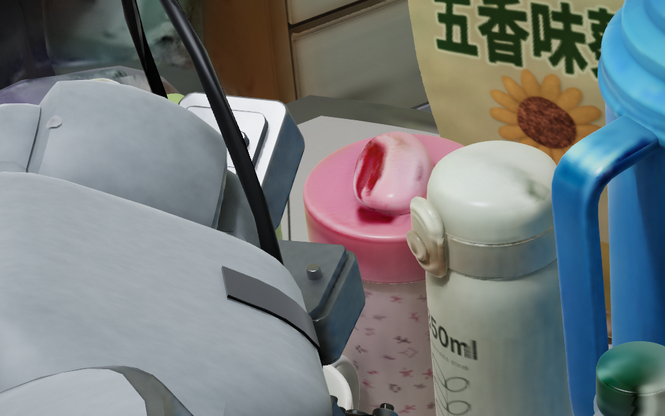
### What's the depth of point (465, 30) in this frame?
1180mm

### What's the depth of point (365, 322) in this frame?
1143mm

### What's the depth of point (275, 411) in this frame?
581mm

